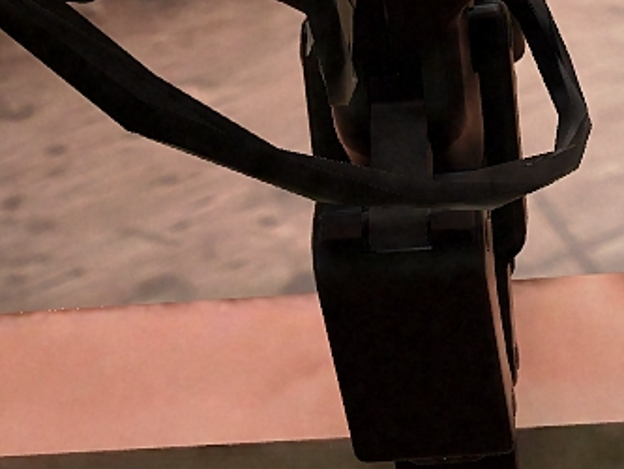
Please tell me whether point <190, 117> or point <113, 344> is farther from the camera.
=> Point <113, 344>
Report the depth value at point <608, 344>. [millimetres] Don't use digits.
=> Six hundred forty millimetres
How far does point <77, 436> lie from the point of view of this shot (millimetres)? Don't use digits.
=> Six hundred thirty-nine millimetres
